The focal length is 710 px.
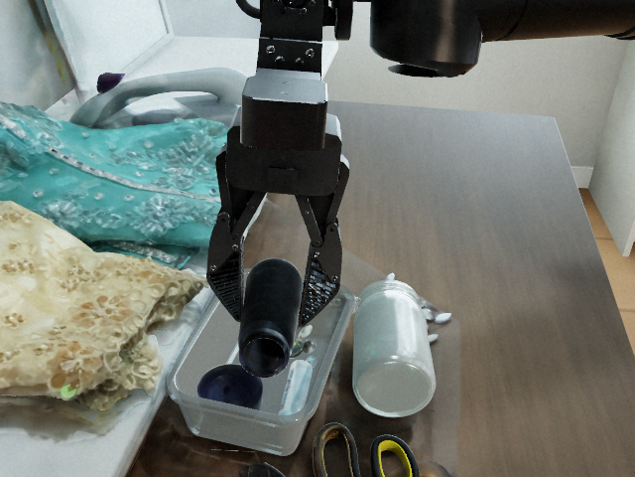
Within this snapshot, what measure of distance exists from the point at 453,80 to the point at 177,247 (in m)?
1.769

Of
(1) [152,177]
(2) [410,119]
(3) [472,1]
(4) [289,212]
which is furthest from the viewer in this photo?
(2) [410,119]

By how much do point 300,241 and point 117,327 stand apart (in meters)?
0.312

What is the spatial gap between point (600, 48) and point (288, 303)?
1.937m

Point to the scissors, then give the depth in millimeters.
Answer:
(337, 432), 562 millimeters

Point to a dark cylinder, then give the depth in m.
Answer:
[278, 328], 0.517 m

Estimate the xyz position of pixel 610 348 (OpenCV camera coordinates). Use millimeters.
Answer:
(275, 103, 668)

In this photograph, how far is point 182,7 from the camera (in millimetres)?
1456

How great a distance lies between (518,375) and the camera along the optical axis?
63.5 centimetres

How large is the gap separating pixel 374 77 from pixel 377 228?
1.516 m

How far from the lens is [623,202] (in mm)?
2091

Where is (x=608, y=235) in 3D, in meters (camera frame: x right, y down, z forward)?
(0.887, -0.011, 2.171)

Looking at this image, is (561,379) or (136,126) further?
(136,126)

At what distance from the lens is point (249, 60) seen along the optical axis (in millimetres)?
1164

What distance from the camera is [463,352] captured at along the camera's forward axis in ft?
2.157

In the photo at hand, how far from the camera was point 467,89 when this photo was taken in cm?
226.0

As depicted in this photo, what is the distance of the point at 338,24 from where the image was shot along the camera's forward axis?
458mm

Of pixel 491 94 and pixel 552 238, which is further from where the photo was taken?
pixel 491 94

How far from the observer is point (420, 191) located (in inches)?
35.58
